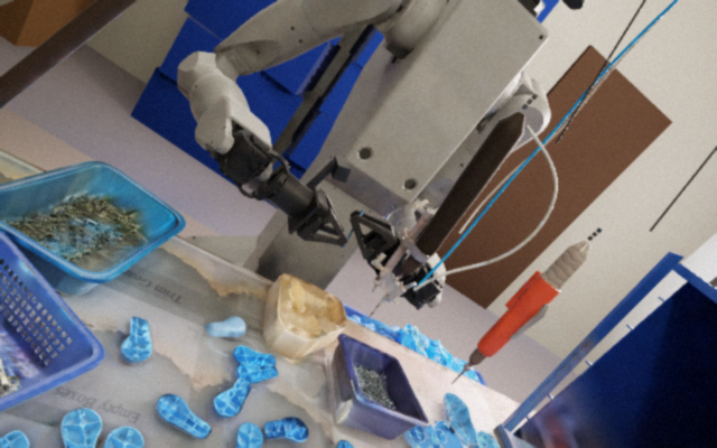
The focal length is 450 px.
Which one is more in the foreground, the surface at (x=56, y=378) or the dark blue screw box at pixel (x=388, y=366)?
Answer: The surface at (x=56, y=378) is in front.
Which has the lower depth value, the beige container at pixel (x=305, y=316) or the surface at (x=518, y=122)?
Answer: Pretty sure it's the surface at (x=518, y=122).
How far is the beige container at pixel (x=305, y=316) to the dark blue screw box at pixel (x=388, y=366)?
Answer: About 18.7 cm apart.
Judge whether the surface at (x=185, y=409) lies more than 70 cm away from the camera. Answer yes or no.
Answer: No.
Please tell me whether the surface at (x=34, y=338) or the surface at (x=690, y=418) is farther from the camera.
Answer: Looks like the surface at (x=690, y=418).
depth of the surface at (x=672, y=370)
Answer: The camera is 93.6 cm from the surface at (x=672, y=370).
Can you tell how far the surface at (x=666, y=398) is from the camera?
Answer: Around 97.1 cm.
